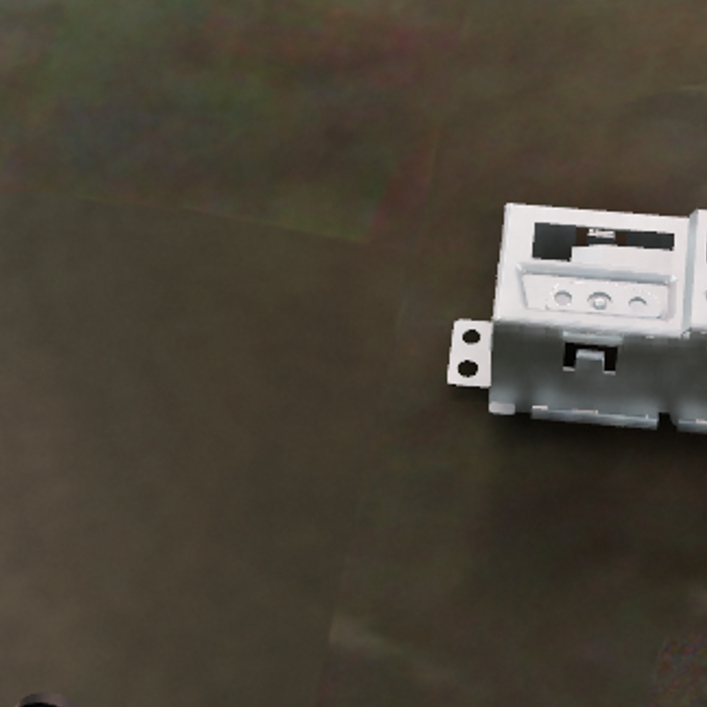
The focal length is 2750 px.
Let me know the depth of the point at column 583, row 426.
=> approximately 47.2 cm
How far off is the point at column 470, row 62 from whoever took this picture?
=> approximately 52.4 cm
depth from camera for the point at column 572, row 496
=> approximately 46.4 cm
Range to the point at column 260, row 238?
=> approximately 49.9 cm
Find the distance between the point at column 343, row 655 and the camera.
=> approximately 44.6 cm
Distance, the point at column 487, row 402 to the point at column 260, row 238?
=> approximately 5.5 cm
